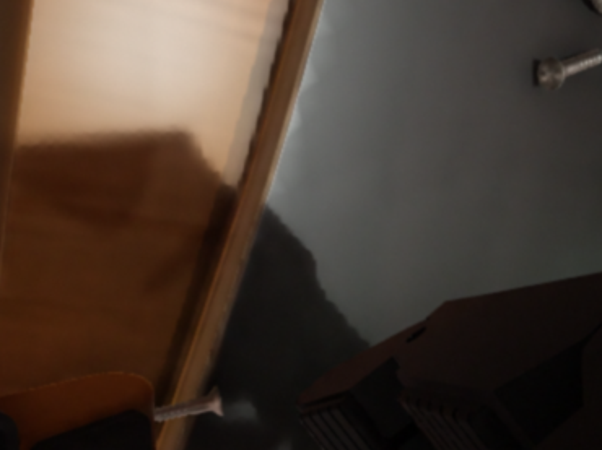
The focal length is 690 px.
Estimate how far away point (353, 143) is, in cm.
13.8
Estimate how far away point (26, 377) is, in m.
0.143
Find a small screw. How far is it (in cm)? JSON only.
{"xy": [202, 403], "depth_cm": 14.2}
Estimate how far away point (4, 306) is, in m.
0.136
